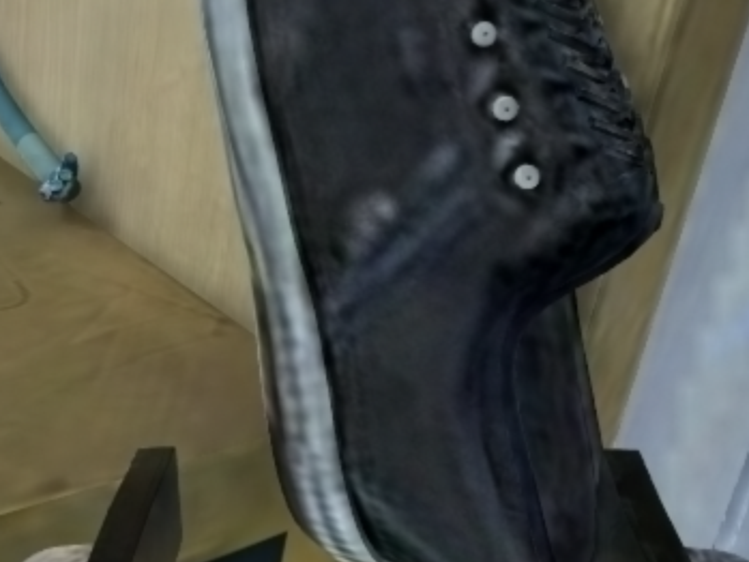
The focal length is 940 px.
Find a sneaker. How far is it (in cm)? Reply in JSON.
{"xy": [385, 179], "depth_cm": 20.0}
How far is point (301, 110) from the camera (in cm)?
20.1
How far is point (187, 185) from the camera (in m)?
0.366
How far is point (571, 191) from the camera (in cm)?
19.8
